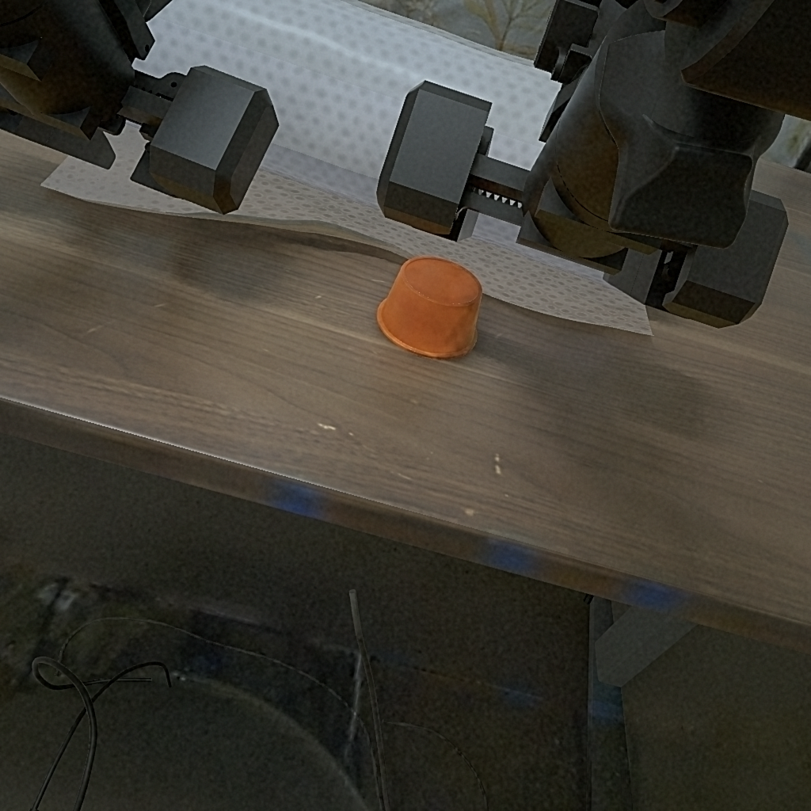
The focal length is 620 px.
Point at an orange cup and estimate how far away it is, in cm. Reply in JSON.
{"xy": [428, 298], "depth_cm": 33.3}
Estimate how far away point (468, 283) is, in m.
0.355
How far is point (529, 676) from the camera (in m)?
1.165
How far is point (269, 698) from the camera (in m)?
1.028
